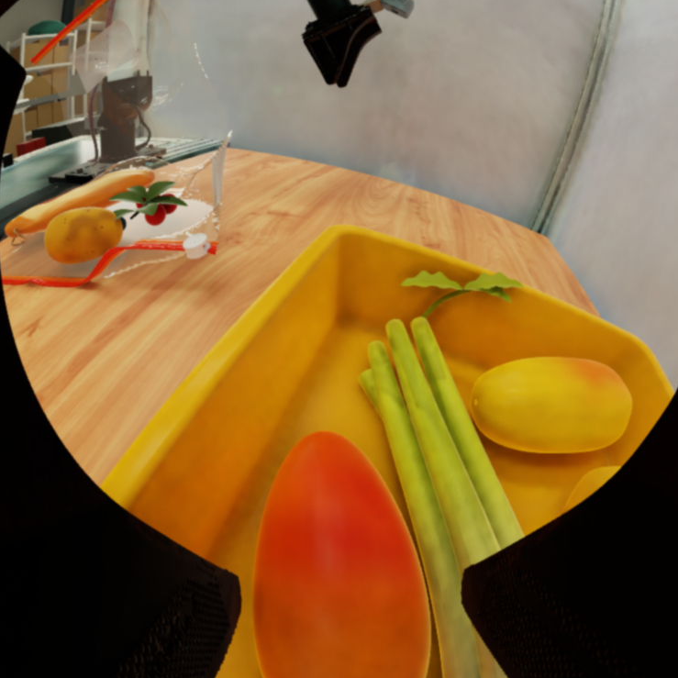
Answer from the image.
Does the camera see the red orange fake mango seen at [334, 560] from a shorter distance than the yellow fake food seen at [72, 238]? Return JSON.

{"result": true}

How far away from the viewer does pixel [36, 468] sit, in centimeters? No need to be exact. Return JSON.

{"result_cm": 2}

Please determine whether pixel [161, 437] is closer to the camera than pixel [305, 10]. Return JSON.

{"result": true}

